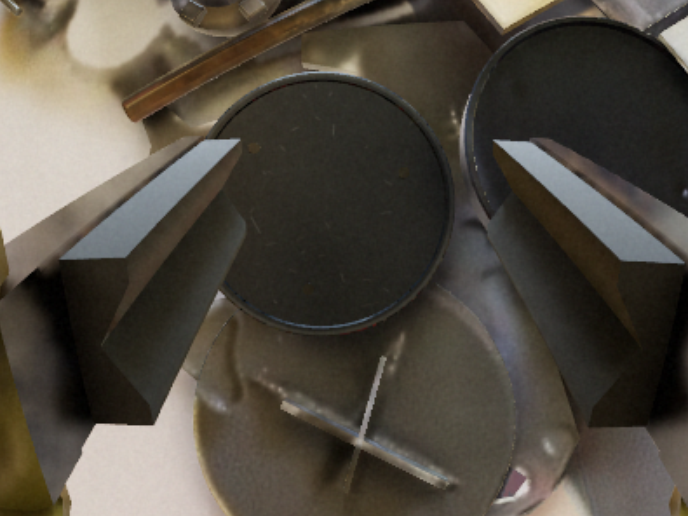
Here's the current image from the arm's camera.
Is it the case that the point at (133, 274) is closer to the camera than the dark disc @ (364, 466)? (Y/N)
Y

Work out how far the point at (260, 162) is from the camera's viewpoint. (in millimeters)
Depth: 175 millimeters.

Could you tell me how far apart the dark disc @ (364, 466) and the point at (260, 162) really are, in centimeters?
My estimate is 9.3 centimeters.

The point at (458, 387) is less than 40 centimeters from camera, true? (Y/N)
Y

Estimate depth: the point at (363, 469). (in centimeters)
I'd say 18.5 centimeters.

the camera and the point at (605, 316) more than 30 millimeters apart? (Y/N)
Y

